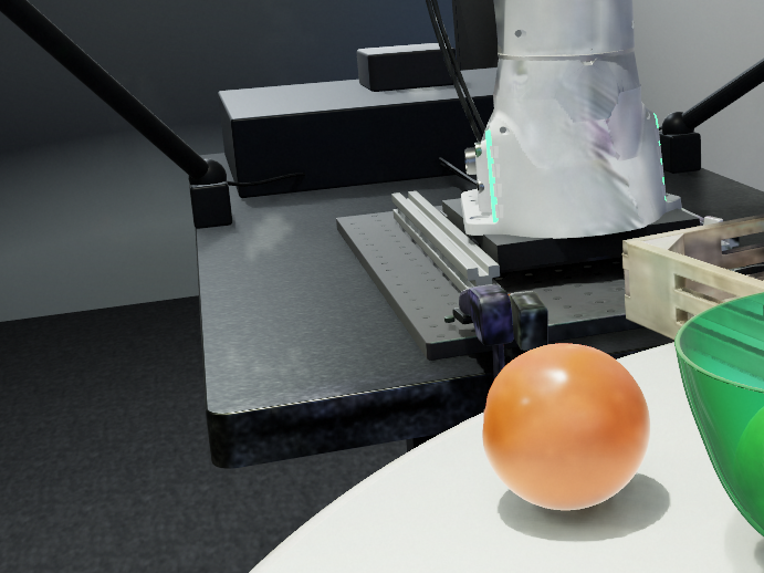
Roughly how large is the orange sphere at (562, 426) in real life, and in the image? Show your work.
True size ≈ 7.0 cm
Endpoints: (483, 426), (650, 426)
Size in the image = 650 - 483 = 167 px
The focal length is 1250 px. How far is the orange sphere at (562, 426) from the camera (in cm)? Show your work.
Depth = focal length * true size / size in the image = 1250 * 7.0 / 167 = 52.4 cm
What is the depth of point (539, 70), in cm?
95.8
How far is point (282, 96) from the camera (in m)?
1.67
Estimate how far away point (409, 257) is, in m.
1.10
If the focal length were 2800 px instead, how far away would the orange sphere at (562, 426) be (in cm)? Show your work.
Depth = focal length * true size / size in the image = 2800 * 7.0 / 167 = 117.4 cm
